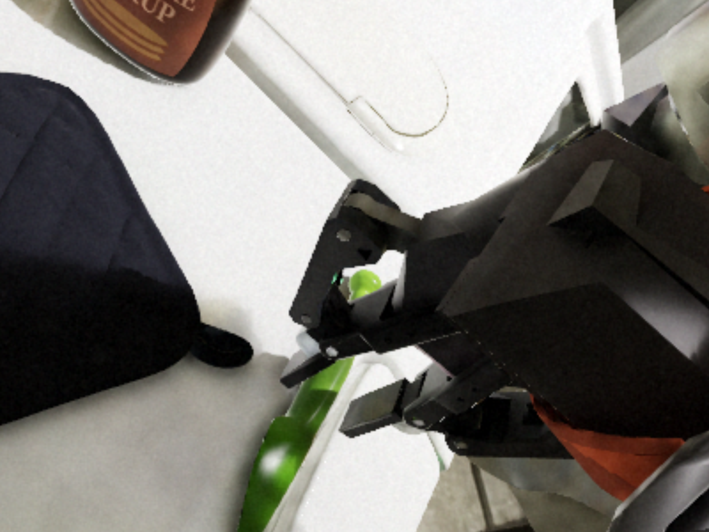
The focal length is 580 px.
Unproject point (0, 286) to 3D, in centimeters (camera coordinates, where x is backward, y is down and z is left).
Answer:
(-20.8, 0.7, 14.4)

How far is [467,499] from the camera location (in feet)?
5.47

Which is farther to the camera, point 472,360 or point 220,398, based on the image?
point 220,398

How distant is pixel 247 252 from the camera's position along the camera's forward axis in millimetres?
317

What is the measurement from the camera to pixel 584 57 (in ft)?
2.95

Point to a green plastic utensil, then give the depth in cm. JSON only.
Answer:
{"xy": [309, 406], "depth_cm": 28.1}

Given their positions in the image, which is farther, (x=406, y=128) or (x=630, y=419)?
(x=406, y=128)

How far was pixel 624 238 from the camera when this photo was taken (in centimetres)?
11.1

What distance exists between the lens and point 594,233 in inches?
4.44

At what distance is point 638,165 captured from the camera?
0.396ft

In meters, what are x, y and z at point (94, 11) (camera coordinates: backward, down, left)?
(-0.302, -0.139, 0.142)

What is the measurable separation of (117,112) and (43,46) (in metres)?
0.05

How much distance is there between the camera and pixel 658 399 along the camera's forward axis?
114mm

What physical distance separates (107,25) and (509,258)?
28.0cm

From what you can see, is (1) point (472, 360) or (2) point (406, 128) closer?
(1) point (472, 360)

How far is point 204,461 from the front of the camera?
9.53 inches

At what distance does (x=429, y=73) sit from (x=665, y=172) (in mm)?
407

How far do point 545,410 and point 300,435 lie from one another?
0.543 feet
